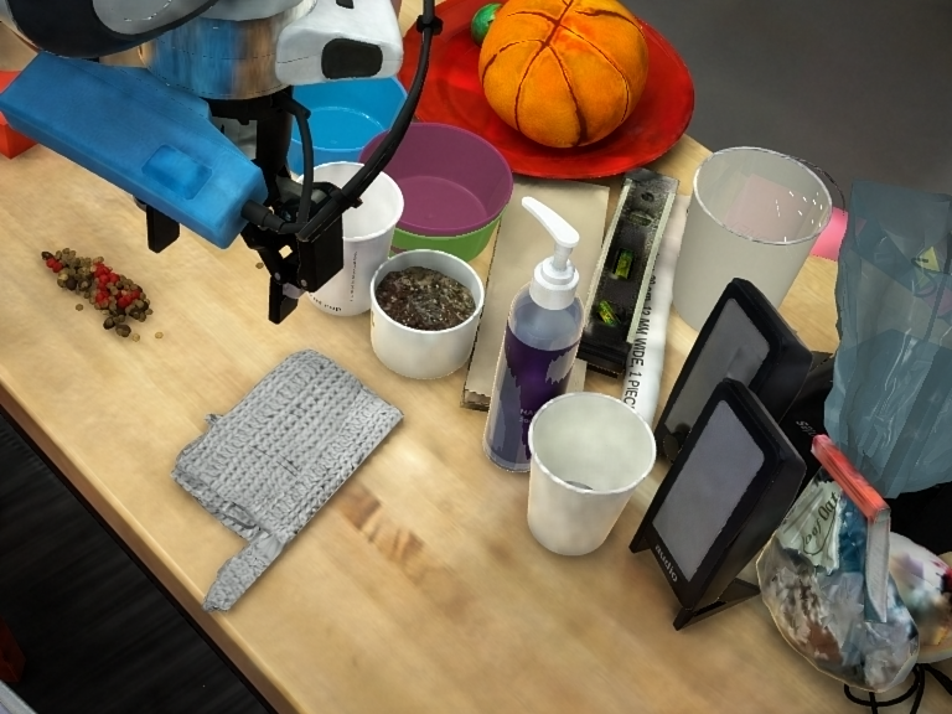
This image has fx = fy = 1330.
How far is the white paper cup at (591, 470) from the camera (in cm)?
87.3
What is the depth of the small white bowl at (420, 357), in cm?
96.2
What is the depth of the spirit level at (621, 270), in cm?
103.4
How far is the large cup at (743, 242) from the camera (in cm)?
94.3
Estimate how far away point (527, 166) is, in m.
1.08
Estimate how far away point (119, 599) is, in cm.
188.9
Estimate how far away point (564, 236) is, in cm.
75.5
